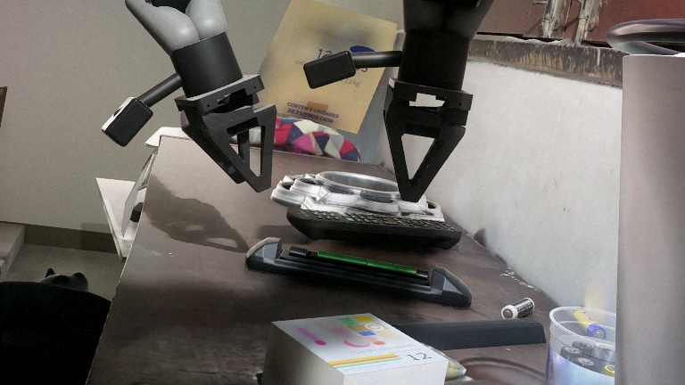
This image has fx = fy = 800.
What's the depth to the black battery cover at pixel (514, 332) in centimeters? Answer in JSON. Answer: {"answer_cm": 68.4}
Range to the green battery at pixel (330, 254) in centimeters? Answer in JSON. Answer: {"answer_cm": 77.2}
How far does the spot at (439, 289) lie from the point of view of this shot in centimeters? Answer in JSON. Answer: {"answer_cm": 75.2}
Determine the additional camera distance of the spot at (346, 81) over the spot at (281, 329). (Unit: centimeters) Answer in JSON. Answer: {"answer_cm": 109.1}
Which of the spot at (637, 315) or the spot at (142, 327) is the shorter distance from the camera? Answer in JSON. Answer: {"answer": "spot at (637, 315)"}
What depth does the camera see the spot at (443, 130) at in centimeters? Answer in JSON. Answer: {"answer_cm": 66.4}
Give the depth of the spot at (174, 339) relative to the camera. (Unit: centimeters) Answer in JSON. Answer: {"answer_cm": 56.9}
